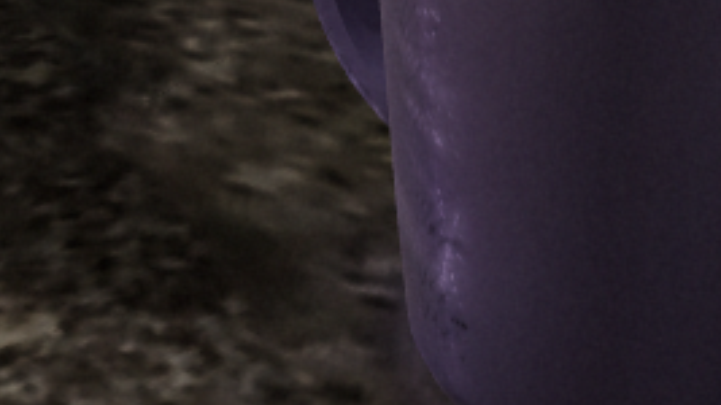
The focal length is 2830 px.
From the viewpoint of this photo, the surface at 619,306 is 45.4 cm away.
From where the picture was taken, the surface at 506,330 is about 46.6 cm away.
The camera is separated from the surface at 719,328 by 45.8 cm.
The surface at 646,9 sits 41.9 cm from the camera.
